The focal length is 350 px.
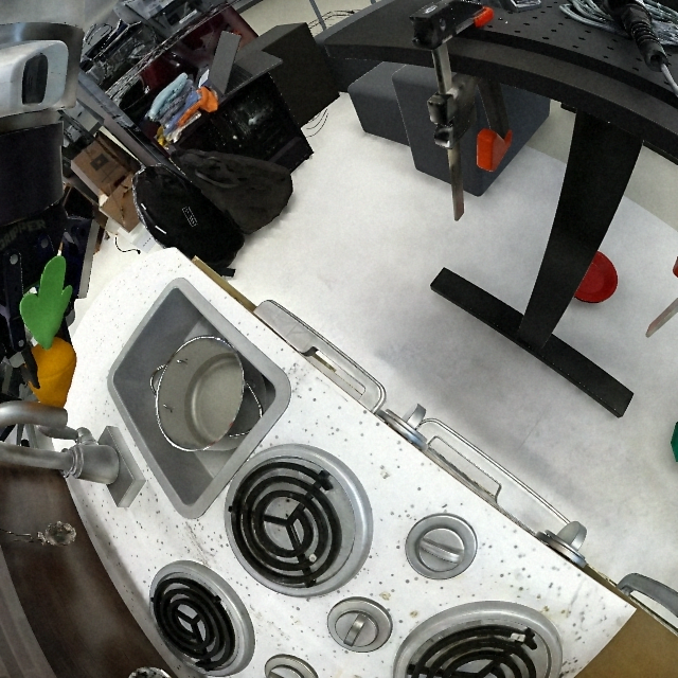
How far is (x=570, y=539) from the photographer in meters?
0.21

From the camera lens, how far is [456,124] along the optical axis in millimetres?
254

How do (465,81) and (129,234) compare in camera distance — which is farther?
(129,234)

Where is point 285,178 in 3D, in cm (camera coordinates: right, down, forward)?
(-18.1, -54.3, 108.0)

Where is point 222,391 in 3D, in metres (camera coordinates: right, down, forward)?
(-0.142, 0.064, 0.406)

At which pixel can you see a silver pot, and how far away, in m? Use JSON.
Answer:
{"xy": [213, 388], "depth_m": 0.413}

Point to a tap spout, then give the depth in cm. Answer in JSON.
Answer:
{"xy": [11, 416], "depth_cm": 18.0}

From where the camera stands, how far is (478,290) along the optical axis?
0.82 metres

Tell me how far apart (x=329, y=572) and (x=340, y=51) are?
1.577ft

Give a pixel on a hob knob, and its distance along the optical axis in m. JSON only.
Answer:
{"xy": [366, 632], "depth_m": 0.198}

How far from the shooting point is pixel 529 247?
0.85 meters

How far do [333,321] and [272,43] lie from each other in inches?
45.31

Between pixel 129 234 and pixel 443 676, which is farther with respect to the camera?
pixel 129 234

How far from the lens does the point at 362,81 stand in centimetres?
100.5

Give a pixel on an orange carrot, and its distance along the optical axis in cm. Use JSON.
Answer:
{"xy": [35, 317], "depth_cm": 16.2}

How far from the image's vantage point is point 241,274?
3.818 feet

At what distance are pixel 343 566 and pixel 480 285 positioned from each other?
803mm

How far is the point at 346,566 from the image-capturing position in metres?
0.22

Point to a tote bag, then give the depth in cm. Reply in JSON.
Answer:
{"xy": [256, 183], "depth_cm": 101.8}

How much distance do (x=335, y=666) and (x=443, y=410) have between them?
650 mm

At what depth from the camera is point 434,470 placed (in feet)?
0.79

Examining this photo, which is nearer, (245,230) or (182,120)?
(182,120)
